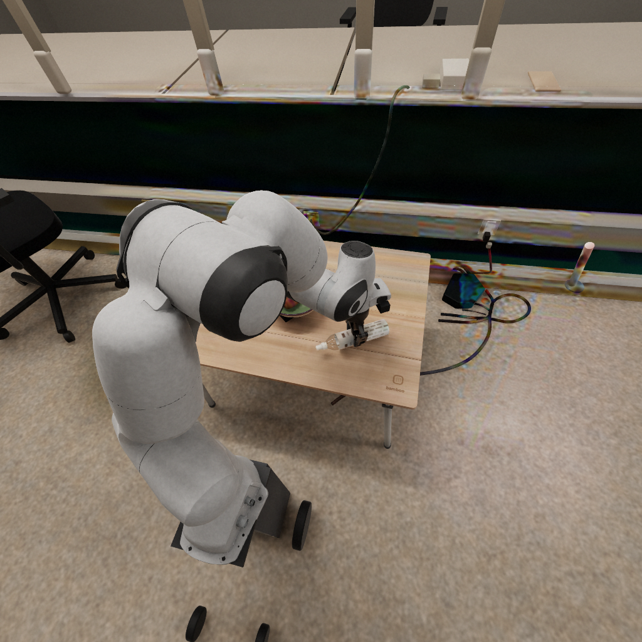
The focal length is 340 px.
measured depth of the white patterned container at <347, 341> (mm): 973
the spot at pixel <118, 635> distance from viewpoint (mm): 1018
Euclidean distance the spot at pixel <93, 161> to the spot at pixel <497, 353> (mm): 2103
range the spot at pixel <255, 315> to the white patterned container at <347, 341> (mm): 652
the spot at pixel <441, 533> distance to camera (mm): 1120
